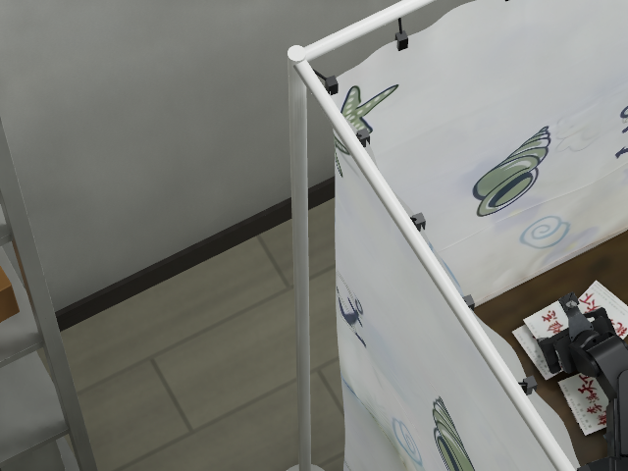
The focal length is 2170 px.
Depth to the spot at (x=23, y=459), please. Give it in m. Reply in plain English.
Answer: The spot at (x=23, y=459) sits 4.27m from the camera.
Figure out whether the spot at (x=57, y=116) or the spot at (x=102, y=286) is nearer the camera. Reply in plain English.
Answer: Between the spot at (x=102, y=286) and the spot at (x=57, y=116), the one more in the foreground is the spot at (x=57, y=116).
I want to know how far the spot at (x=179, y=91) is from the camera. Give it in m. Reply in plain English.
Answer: Judging by eye, the spot at (x=179, y=91) is 4.14m from the camera.
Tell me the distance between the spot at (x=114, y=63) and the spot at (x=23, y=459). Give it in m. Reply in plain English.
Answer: Going straight from the spot at (x=114, y=63) to the spot at (x=23, y=459) covers 0.85m.
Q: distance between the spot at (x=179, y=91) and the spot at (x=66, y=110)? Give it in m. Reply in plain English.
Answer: The distance of the spot at (x=179, y=91) from the spot at (x=66, y=110) is about 0.26m.
